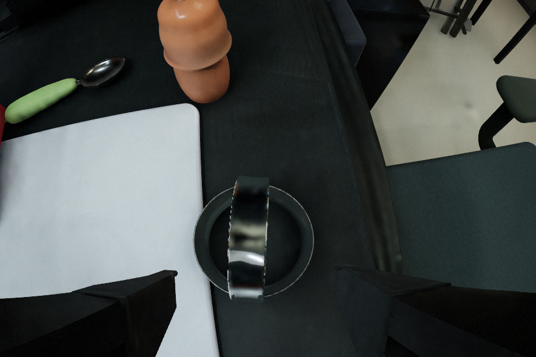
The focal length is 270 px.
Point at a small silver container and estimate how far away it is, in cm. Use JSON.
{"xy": [250, 289], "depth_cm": 8.0}
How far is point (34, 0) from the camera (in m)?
0.20
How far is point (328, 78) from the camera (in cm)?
18.6
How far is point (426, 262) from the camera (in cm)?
28.7
